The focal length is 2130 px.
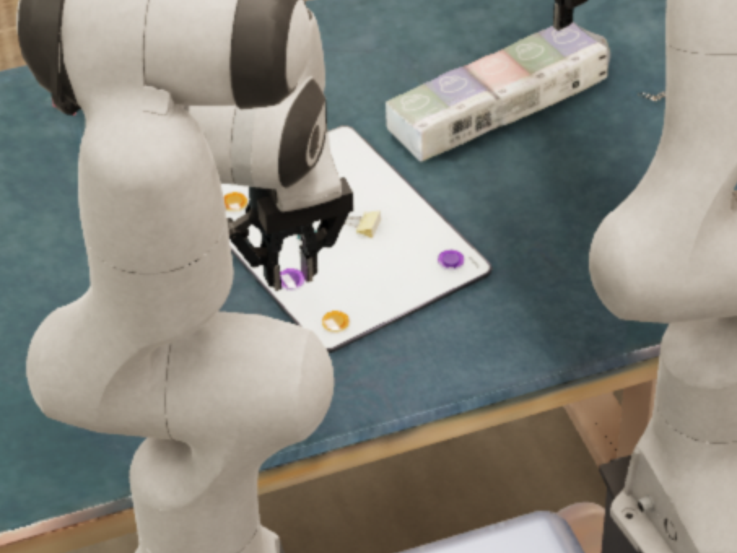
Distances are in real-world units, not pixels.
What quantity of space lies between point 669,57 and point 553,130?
27.67 inches

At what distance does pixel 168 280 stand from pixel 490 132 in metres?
0.958

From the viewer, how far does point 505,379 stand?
2.221 metres

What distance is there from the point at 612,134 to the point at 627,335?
328mm

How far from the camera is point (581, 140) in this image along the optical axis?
248.8 centimetres

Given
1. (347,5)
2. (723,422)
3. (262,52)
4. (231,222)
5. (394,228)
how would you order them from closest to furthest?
(262,52) → (723,422) → (231,222) → (394,228) → (347,5)

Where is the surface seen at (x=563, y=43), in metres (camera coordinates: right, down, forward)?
(0.234, -0.279, 2.546)

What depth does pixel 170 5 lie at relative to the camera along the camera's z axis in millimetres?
1537

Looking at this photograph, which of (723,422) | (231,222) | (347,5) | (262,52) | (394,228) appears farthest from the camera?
(347,5)

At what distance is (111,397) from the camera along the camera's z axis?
1728 millimetres

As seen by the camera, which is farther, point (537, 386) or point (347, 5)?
point (347, 5)

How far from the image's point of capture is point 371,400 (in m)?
2.204

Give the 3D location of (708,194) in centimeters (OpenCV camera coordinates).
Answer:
(28.7, -6.9, 179.3)

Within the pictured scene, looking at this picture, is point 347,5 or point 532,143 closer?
point 532,143

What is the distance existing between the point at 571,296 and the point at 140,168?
86.6cm

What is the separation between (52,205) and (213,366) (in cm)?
75.6

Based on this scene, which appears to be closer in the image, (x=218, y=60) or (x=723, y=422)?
(x=218, y=60)

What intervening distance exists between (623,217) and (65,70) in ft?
1.732

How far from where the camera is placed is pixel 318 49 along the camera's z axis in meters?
2.000

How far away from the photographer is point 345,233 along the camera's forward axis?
237.5cm

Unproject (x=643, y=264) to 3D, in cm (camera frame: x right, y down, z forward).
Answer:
(23.5, -1.0, 181.4)

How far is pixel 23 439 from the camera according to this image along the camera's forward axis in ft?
7.139

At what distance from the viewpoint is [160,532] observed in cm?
185.4
